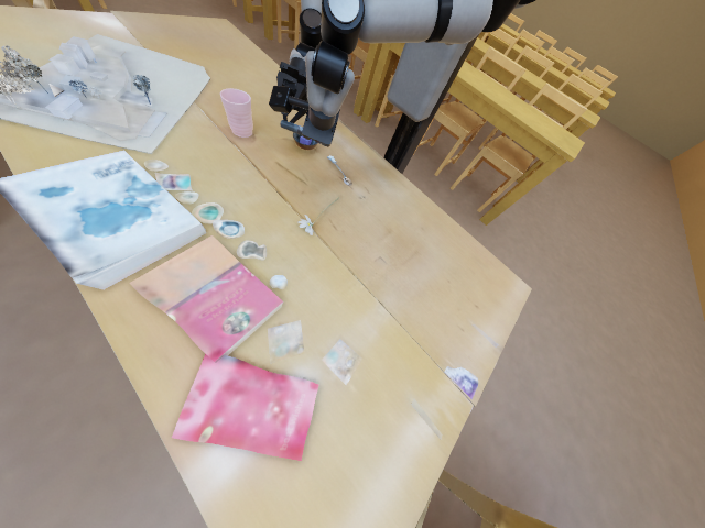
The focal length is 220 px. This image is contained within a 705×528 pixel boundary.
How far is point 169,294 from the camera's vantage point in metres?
0.403

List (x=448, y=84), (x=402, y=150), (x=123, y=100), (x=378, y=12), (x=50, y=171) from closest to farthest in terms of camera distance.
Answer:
(x=378, y=12)
(x=50, y=171)
(x=123, y=100)
(x=448, y=84)
(x=402, y=150)

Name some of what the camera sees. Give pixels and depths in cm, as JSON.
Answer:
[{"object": "teal sticker", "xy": [215, 210], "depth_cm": 53.3}, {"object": "pink pouch", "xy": [256, 417], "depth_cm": 35.9}, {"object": "pink book", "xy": [209, 278], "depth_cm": 43.6}, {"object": "pink plastic cup", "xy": [229, 98], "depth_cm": 63.4}, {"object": "white book", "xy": [134, 219], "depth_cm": 44.0}]

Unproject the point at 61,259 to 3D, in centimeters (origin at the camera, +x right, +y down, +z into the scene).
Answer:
(-49.8, -0.8, 36.9)

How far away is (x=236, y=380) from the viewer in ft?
1.233

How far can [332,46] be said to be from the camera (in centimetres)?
35.1

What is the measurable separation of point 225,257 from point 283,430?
34.9 centimetres

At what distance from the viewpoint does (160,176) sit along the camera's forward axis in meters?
0.538

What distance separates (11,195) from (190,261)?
0.319 meters

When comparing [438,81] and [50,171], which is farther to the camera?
[438,81]

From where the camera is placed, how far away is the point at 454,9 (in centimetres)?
33.9

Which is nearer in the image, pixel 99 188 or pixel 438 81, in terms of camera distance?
pixel 99 188

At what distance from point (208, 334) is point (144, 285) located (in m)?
0.155

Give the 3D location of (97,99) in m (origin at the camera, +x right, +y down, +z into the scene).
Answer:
(-0.686, -0.443, 0.581)

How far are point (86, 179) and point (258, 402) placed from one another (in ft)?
1.895

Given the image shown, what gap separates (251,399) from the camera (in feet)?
1.210

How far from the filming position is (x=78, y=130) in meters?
0.537

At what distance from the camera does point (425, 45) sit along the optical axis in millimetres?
655
